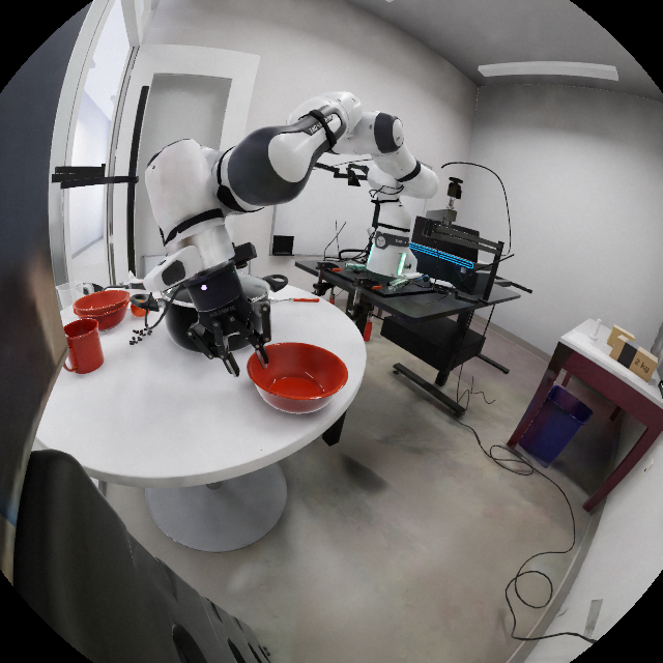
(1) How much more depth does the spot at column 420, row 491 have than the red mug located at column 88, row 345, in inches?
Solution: About 27.5 inches.
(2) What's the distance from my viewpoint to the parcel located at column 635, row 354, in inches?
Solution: About 32.5 inches.
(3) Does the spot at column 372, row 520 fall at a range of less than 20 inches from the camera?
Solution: No.
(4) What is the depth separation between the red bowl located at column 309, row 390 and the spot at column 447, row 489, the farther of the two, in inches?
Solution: About 24.0 inches.
